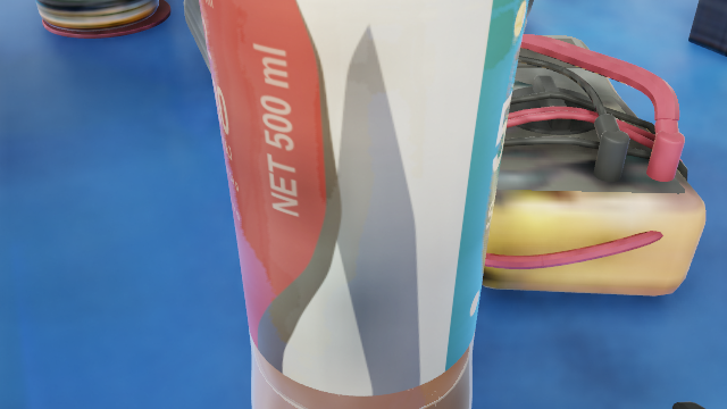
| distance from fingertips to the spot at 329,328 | 0.04 m |
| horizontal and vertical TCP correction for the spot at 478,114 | 0.02 m right / 0.04 m up |
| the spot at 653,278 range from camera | 0.26 m |
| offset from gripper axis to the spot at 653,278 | 0.10 m right / 0.06 m down |
